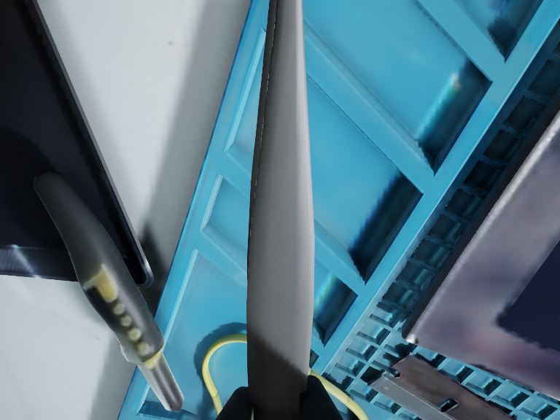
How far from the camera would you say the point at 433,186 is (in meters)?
0.129

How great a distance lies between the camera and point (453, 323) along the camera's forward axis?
0.486 ft

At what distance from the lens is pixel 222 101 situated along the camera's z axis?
131 millimetres

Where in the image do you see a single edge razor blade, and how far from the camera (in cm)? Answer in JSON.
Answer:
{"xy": [422, 397], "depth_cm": 17.3}

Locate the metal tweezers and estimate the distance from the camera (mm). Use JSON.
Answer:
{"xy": [272, 178], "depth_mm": 69}

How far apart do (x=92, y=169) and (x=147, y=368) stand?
0.182 feet

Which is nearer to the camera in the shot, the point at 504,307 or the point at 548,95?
the point at 548,95

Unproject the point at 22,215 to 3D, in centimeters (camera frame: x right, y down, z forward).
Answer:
(-6.9, 0.1, 17.3)

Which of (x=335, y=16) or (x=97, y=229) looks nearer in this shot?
(x=335, y=16)

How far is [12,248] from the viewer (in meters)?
0.183

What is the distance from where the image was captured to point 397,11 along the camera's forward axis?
114 mm

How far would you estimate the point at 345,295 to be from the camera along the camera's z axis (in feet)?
0.523

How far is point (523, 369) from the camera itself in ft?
0.499

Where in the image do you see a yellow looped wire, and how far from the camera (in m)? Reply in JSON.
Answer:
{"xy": [214, 396], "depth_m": 0.196}

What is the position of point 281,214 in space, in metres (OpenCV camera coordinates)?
(0.000, 0.001, 0.073)

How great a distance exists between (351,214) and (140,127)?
0.052 m

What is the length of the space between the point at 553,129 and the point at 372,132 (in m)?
0.033

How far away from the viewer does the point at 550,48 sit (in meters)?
0.111

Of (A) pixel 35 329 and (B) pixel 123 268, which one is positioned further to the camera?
(A) pixel 35 329
